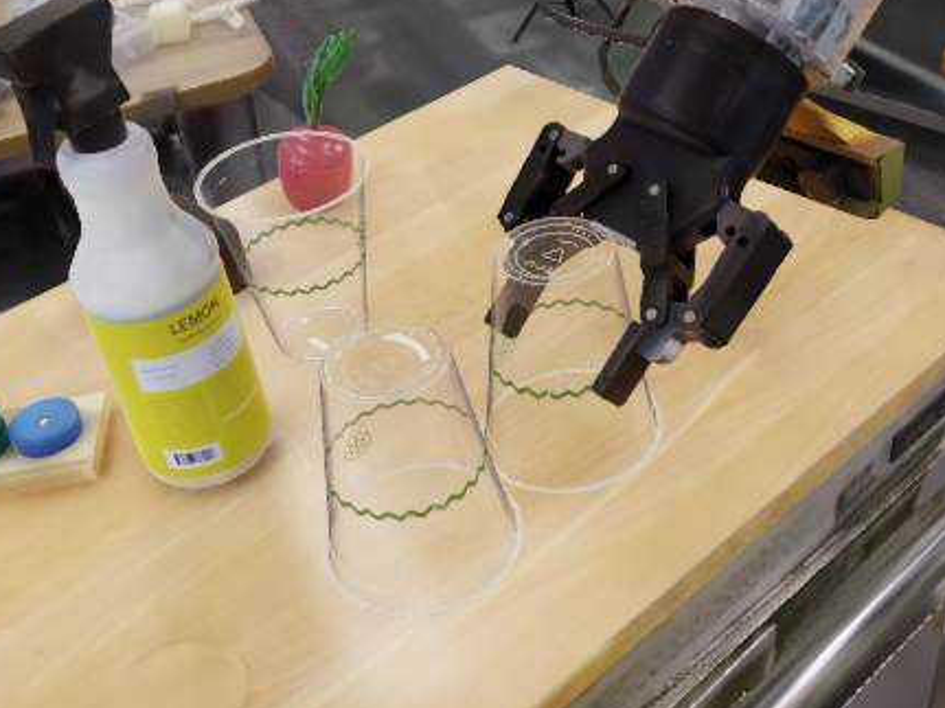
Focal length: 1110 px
To fit around the spray bottle located at [194, 349], the fingers should spread 6.6 centimeters.
Comparing the clear cup located at [555, 325] and the blue disc located at [62, 424], the more distant object is the blue disc.
The estimated depth of the spray bottle located at [194, 349] from the camera is 50.9 centimeters.
